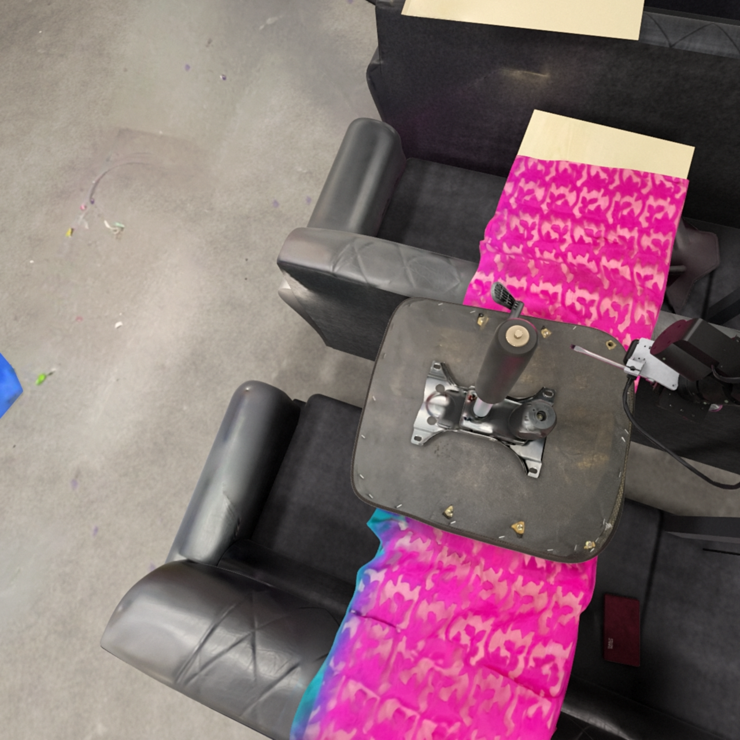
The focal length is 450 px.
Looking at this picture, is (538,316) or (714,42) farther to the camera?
(714,42)

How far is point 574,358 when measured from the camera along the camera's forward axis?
871 millimetres

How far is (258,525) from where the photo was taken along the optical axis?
1.295 m

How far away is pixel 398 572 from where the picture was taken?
2.811 feet

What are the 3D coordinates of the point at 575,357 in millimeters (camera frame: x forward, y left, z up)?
(871, -395, 24)

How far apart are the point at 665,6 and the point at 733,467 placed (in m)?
1.881

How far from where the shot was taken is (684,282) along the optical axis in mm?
1352

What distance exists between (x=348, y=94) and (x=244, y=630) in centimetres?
216.0

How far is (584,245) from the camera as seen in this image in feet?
3.315

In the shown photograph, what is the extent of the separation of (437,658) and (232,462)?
2.111 ft

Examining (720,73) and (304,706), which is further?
(720,73)

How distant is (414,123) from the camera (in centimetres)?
170.3

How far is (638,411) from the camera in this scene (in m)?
1.228

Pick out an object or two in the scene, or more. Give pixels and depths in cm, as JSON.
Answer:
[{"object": "chair tilt mechanism", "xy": [484, 409], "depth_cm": 74.9}, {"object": "maroon notebook", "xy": [622, 633], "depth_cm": 111.6}]

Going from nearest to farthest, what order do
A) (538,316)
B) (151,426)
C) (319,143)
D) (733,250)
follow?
(538,316) < (733,250) < (151,426) < (319,143)

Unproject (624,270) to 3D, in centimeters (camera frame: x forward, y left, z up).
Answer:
(98.7, -55.5, 21.6)

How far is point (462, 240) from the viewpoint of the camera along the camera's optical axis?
4.856 feet

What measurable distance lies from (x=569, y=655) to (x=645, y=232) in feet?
2.879
